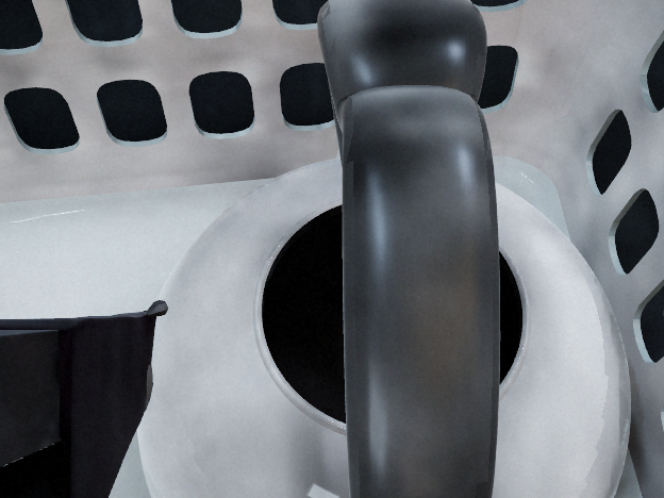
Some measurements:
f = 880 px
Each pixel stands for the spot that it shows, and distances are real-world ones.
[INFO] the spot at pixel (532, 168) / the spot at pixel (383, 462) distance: 0.165 m
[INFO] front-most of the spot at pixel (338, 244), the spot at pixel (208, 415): The spot at pixel (208, 415)
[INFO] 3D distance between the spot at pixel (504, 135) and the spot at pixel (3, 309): 0.157 m
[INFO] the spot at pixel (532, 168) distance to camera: 0.272 m
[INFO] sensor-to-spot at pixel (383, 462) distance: 0.127 m
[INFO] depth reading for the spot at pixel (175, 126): 0.249 m
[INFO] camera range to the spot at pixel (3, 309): 0.252 m
